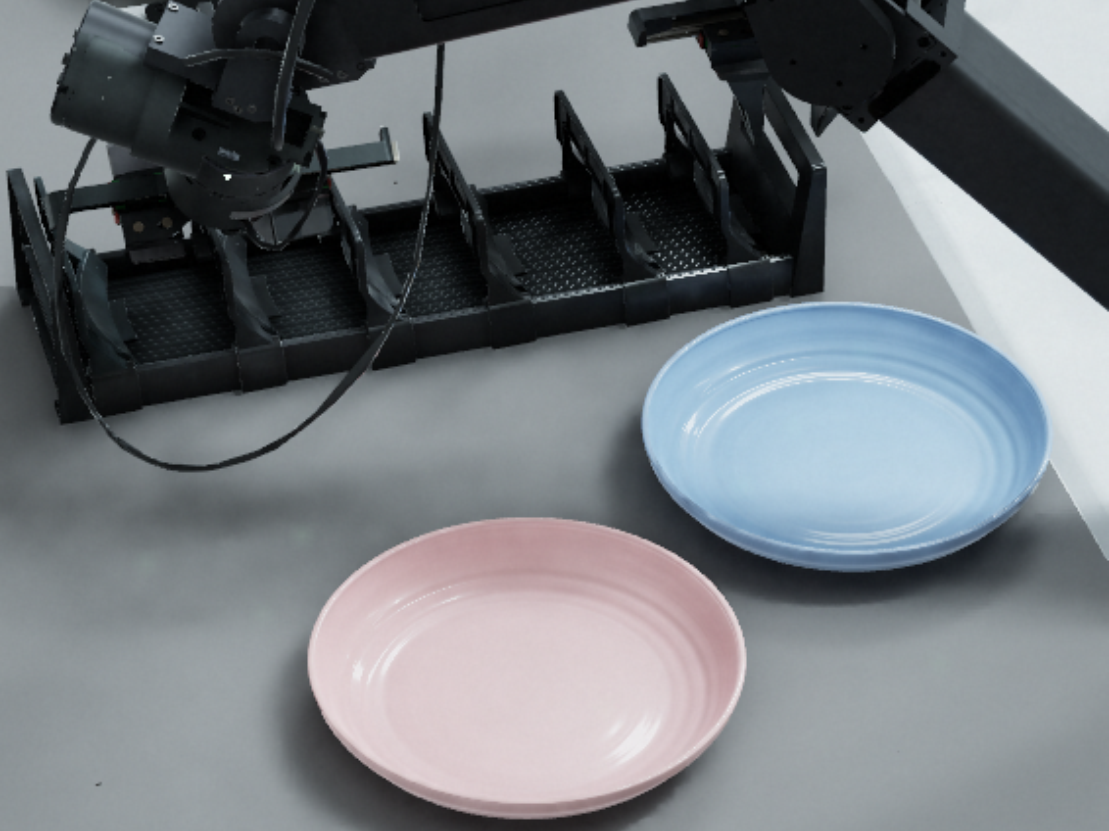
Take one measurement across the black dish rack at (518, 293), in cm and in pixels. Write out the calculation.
Actual span ≈ 12.0 cm
Edge pixels: (569, 102), (608, 327)
Span in pixels = √((608 - 569)² + (327 - 102)²) = 228 px
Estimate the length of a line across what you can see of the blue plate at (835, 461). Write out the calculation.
Actual span ≈ 19.7 cm
Edge pixels: (642, 437), (1052, 437)
Span in pixels = 1052 - 642 = 410 px
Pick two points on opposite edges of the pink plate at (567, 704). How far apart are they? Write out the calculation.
Actual span ≈ 19.8 cm
Edge pixels: (308, 668), (744, 668)
Span in pixels = 744 - 308 = 436 px
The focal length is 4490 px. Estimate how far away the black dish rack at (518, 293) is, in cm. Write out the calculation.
Distance from the camera = focal length · actual span / span in pixels = 4490 · 12.0 / 228 = 236.3 cm
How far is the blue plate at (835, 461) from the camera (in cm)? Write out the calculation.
Distance from the camera = focal length · actual span / span in pixels = 4490 · 19.7 / 410 = 215.7 cm
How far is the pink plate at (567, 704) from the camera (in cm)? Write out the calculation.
Distance from the camera = focal length · actual span / span in pixels = 4490 · 19.8 / 436 = 203.9 cm
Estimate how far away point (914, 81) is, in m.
1.99
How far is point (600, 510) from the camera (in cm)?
216.5
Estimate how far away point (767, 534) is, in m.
2.14
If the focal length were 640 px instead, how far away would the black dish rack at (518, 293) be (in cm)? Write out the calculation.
Distance from the camera = focal length · actual span / span in pixels = 640 · 12.0 / 228 = 33.7 cm
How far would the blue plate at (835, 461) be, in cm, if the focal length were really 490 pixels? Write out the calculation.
Distance from the camera = focal length · actual span / span in pixels = 490 · 19.7 / 410 = 23.5 cm
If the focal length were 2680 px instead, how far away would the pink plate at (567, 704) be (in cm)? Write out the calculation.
Distance from the camera = focal length · actual span / span in pixels = 2680 · 19.8 / 436 = 121.7 cm
